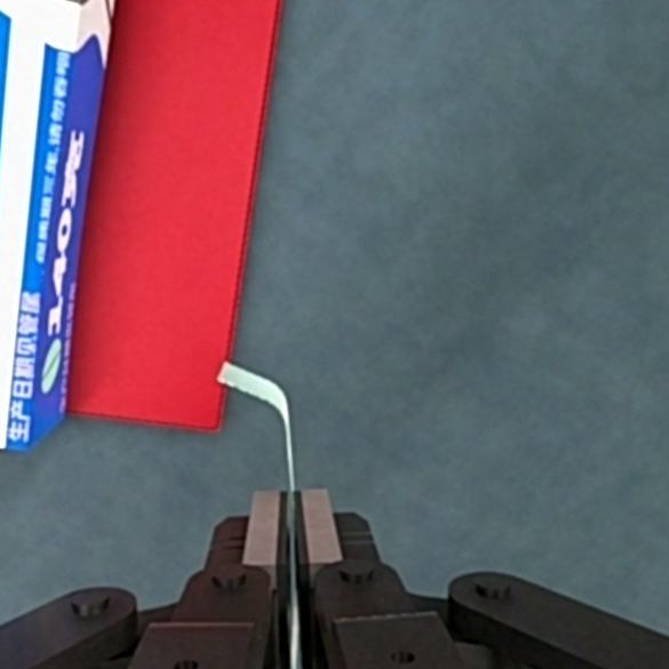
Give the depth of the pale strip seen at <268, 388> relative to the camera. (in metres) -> 0.151 meters
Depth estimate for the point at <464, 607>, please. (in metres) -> 0.101 meters
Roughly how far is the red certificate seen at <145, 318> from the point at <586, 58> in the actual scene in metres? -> 0.150 meters
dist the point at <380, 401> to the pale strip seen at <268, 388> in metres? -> 0.102 meters
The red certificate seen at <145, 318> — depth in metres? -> 0.236 meters
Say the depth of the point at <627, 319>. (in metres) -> 0.250 meters
